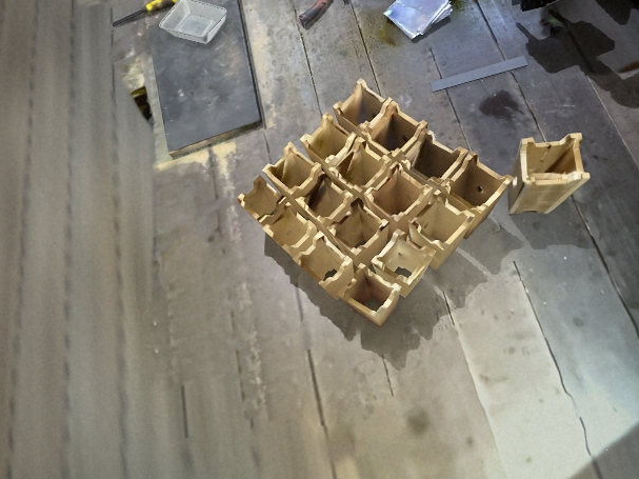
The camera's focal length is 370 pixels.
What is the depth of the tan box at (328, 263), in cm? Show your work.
Actual span ≈ 7.6 cm
Opposite edges: (314, 279), (340, 251)
Apparent span = √((340 − 314)² + (279 − 251)²) = 38 px
Distance = focal length × actual span / apparent span = 370 × 7.6 / 38 = 74.0 cm
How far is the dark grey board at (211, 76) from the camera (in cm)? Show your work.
Actual span ≈ 30.9 cm
Opposite edges: (156, 87), (252, 68)
Apparent span = √((252 − 156)² + (87 − 68)²) = 98 px
Distance = focal length × actual span / apparent span = 370 × 30.9 / 98 = 116.7 cm
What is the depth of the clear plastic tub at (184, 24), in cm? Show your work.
Actual span ≈ 12.8 cm
Opposite edges: (187, 39), (198, 1)
Apparent span = √((198 − 187)² + (39 − 1)²) = 40 px
Distance = focal length × actual span / apparent span = 370 × 12.8 / 40 = 118.4 cm
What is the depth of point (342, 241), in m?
0.750
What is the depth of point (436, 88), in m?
0.959
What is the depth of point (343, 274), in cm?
74.6
